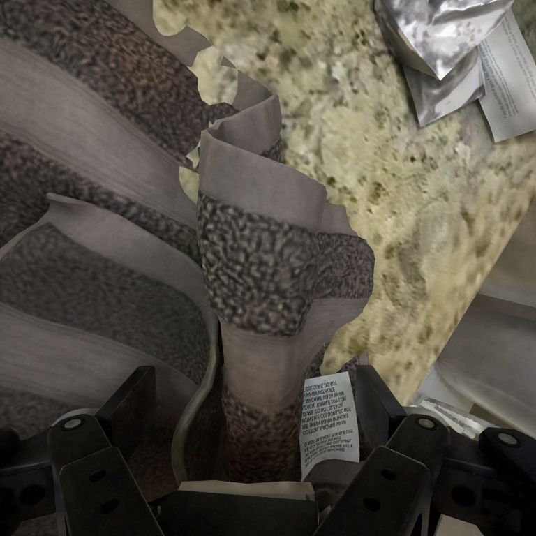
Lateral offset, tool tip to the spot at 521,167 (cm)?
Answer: 19.6 centimeters to the right.
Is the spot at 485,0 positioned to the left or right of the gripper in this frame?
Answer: Right.
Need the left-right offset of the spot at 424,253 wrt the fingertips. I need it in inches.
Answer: 4.5 inches to the right.
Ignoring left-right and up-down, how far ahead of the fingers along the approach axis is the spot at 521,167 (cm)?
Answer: Roughly 10.4 centimeters.
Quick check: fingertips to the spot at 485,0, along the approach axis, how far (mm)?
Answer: Roughly 42 millimeters.
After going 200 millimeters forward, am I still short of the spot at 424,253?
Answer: No.
